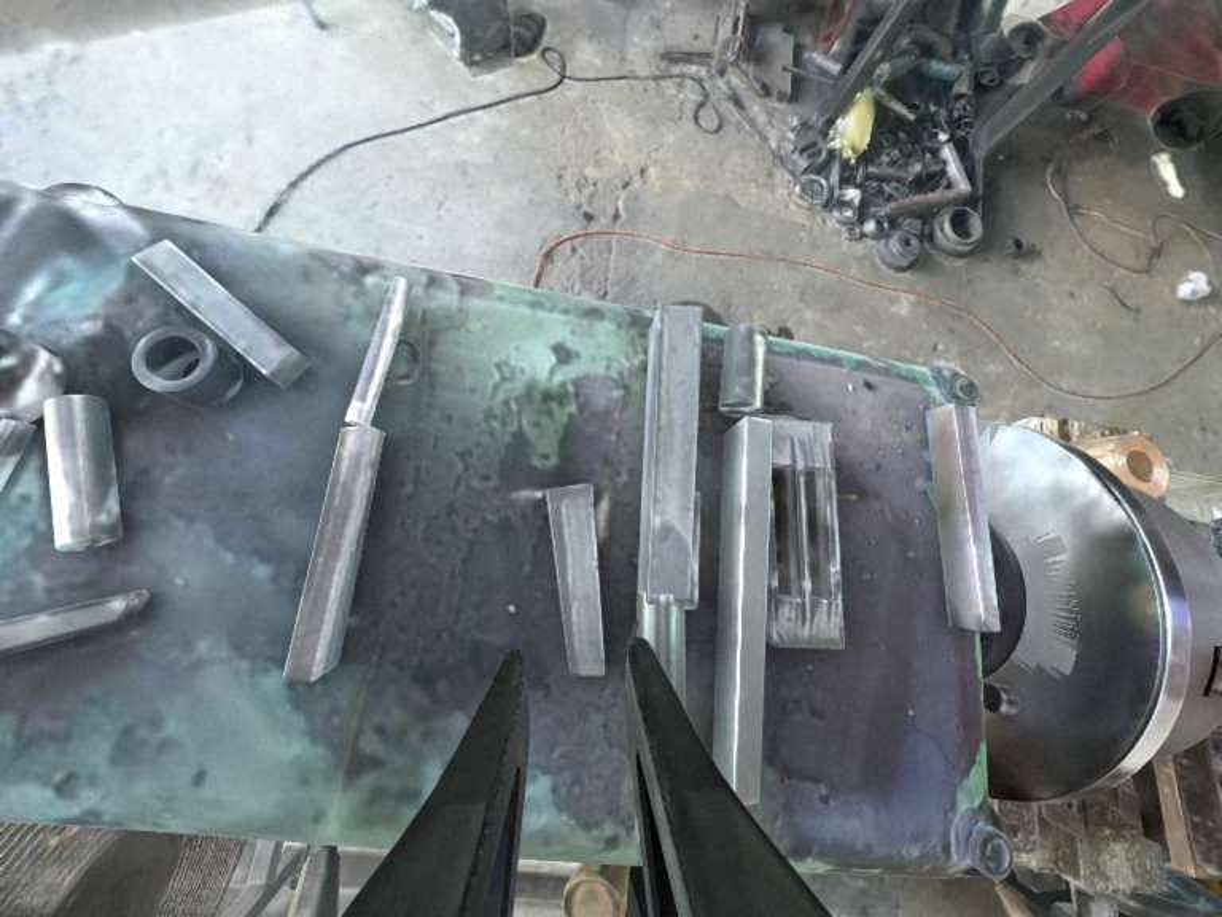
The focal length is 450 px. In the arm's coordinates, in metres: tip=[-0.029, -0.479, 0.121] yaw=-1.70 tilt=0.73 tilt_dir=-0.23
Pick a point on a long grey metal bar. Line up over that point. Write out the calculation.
Long grey metal bar: at (675, 511)
Spot straight below the gripper: (569, 637)
Offset right in the picture ≈ 0.031 m
Offset up in the picture ≈ 0.033 m
Picture right, in the arm's axes = (cos(yaw), sin(yaw)) = (cos(-1.70), sin(-1.70)) = (-0.129, -0.992)
Picture up, in the arm's axes = (-sin(yaw), cos(yaw)) = (0.992, -0.129)
Move = offset right × picture right + offset up × picture up = 0.031 × (-0.129, -0.992) + 0.033 × (0.992, -0.129) = (0.029, -0.035) m
New position = tip + move = (-0.029, -0.479) + (0.029, -0.035) = (0.000, -0.514) m
Length of the move = √(0.029² + (-0.035)²) = 0.045 m
Lined up before moving (within 0.02 m)? 0.045 ≥ 0.02, so no
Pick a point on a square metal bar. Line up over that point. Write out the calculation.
Square metal bar: at (737, 623)
Spot straight below the gripper: (569, 637)
Offset right in the picture ≈ 0.047 m
Offset up in the picture ≈ 0.002 m
Picture right, in the arm's axes = (cos(yaw), sin(yaw)) = (cos(-1.70), sin(-1.70)) = (-0.129, -0.992)
Picture up, in the arm's axes = (-sin(yaw), cos(yaw)) = (0.992, -0.129)
Move = offset right × picture right + offset up × picture up = 0.047 × (-0.129, -0.992) + 0.002 × (0.992, -0.129) = (-0.004, -0.047) m
New position = tip + move = (-0.029, -0.479) + (-0.004, -0.047) = (-0.033, -0.526) m
Length of the move = √((-0.004)² + (-0.047)²) = 0.047 m
Lined up before moving (within 0.02 m)? 0.047 ≥ 0.02, so no
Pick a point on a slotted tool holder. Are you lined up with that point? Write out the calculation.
Slotted tool holder: at (799, 572)
Spot straight below the gripper: (569, 637)
Offset right in the picture ≈ 0.069 m
Offset up in the picture ≈ 0.015 m
Picture right, in the arm's axes = (cos(yaw), sin(yaw)) = (cos(-1.70), sin(-1.70)) = (-0.129, -0.992)
Picture up, in the arm's axes = (-sin(yaw), cos(yaw)) = (0.992, -0.129)
Move = offset right × picture right + offset up × picture up = 0.069 × (-0.129, -0.992) + 0.015 × (0.992, -0.129) = (0.006, -0.070) m
New position = tip + move = (-0.029, -0.479) + (0.006, -0.070) = (-0.023, -0.549) m
Length of the move = √(0.006² + (-0.070)²) = 0.070 m
Lined up (within 0.02 m)? 0.070 ≥ 0.02, so no
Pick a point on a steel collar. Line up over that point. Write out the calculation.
Steel collar: at (164, 376)
Spot straight below the gripper: (569, 637)
Offset right in the picture ≈ -0.111 m
Offset up in the picture ≈ 0.073 m
Picture right, in the arm's axes = (cos(yaw), sin(yaw)) = (cos(-1.70), sin(-1.70)) = (-0.129, -0.992)
Picture up, in the arm's axes = (-sin(yaw), cos(yaw)) = (0.992, -0.129)
Move = offset right × picture right + offset up × picture up = -0.111 × (-0.129, -0.992) + 0.073 × (0.992, -0.129) = (0.087, 0.101) m
New position = tip + move = (-0.029, -0.479) + (0.087, 0.101) = (0.058, -0.378) m
Length of the move = √(0.087² + 0.101²) = 0.133 m
Lined up before moving (within 0.02 m)? 0.133 ≥ 0.02, so no
